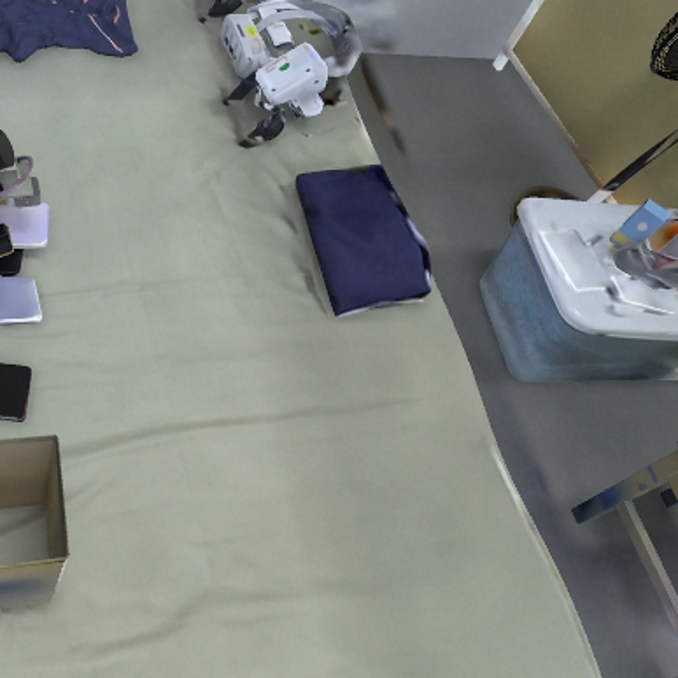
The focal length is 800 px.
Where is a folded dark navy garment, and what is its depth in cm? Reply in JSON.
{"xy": [356, 256], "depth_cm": 145.6}
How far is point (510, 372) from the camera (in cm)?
205.1
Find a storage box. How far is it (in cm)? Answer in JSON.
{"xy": [524, 291], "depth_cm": 196.0}
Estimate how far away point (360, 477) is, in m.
1.283
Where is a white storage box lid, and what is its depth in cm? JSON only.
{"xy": [591, 274], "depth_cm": 186.7}
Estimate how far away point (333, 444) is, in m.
1.303
